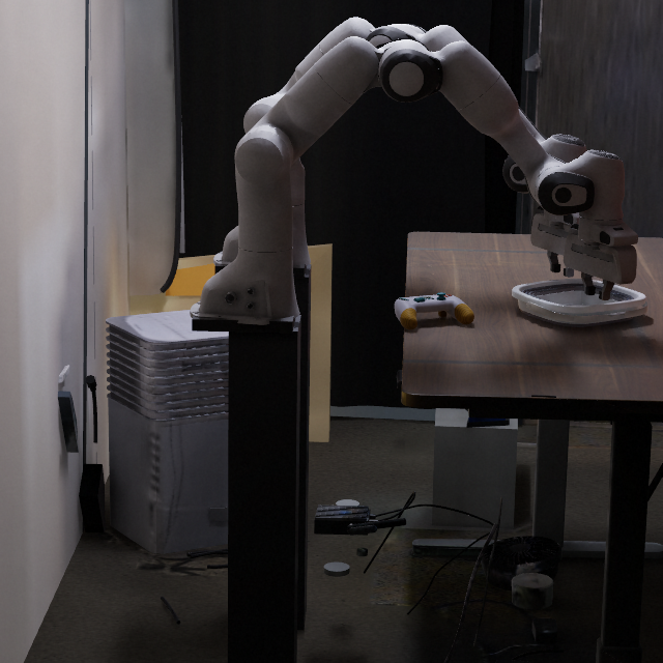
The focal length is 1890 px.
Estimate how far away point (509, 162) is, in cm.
403.0
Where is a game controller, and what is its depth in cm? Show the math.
Pixel: (440, 300)
Opposite edges: (395, 313), (469, 307)
Apparent size = √((469 − 395)² + (313 − 307)²) = 74 px
Physical size ≈ 15.4 cm
Distance from the camera = focal length × physical size ÷ apparent size = 1890 × 15.4 ÷ 74 = 393.3 cm
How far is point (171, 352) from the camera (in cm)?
484.0
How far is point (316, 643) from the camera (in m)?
4.44
